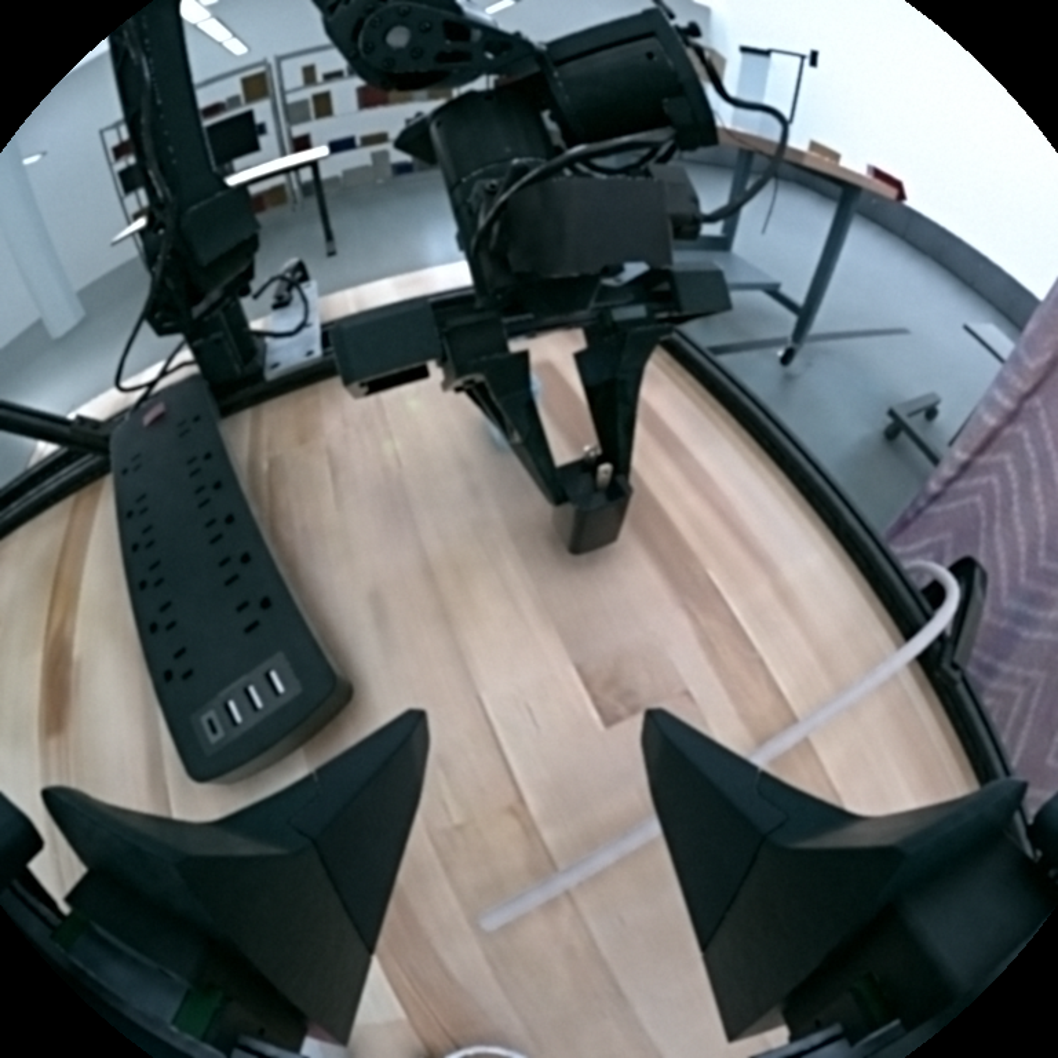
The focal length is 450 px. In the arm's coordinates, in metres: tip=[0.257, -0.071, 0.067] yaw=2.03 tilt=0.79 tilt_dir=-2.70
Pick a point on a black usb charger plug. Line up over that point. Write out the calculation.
Black usb charger plug: pixel (608, 498)
Spot straight below the gripper: (529, 764)
Error right in the picture: about 0.034 m
Error up in the picture: about 0.108 m
Picture right, in the arm's axes = (cos(yaw), sin(yaw)) = (cos(2.03), sin(2.03)) = (-0.443, 0.896)
Picture up, in the arm's axes = (-sin(yaw), cos(yaw)) = (-0.896, -0.443)
Move = error right * picture right + error up * picture up = 0.034 * (-0.443, 0.896) + 0.108 * (-0.896, -0.443) = (-0.112, -0.017) m
New position = tip + move = (0.257, -0.071) + (-0.112, -0.017) = (0.145, -0.088) m
Length of the move = sqrt((-0.112)^2 + (-0.017)^2) = 0.113 m
Lined up to begin with (within 0.02 m)? 0.113 >= 0.02, so no
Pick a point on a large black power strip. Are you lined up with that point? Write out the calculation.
Large black power strip: pixel (236, 718)
Spot straight below the gripper: (529, 764)
Error right in the picture: about -0.135 m
Error up in the picture: about 0.004 m
Picture right, in the arm's axes = (cos(yaw), sin(yaw)) = (cos(2.03), sin(2.03)) = (-0.443, 0.896)
Picture up, in the arm's axes = (-sin(yaw), cos(yaw)) = (-0.896, -0.443)
Move = error right * picture right + error up * picture up = -0.135 * (-0.443, 0.896) + 0.004 * (-0.896, -0.443) = (0.056, -0.123) m
New position = tip + move = (0.257, -0.071) + (0.056, -0.123) = (0.313, -0.194) m
Length of the move = sqrt(0.056^2 + (-0.123)^2) = 0.135 m
Lined up (within 0.02 m)? 0.135 >= 0.02, so no
